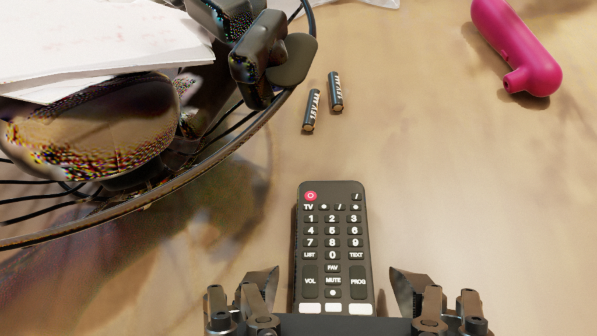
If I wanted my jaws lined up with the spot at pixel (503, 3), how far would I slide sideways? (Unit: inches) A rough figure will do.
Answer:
That's 6 in right.
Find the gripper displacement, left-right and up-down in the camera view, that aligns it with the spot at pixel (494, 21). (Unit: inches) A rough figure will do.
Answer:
Move the gripper 6 in right and 7 in up.
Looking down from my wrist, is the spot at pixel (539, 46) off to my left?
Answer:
Nope
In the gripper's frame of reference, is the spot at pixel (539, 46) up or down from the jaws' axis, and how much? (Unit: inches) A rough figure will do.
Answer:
The up/down offset of the spot at pixel (539, 46) from the tool axis, in the tool frame, is 6 in up.
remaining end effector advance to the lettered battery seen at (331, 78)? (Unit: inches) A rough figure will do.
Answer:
Looks like 5 in.
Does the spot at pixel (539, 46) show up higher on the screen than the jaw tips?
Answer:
Yep.
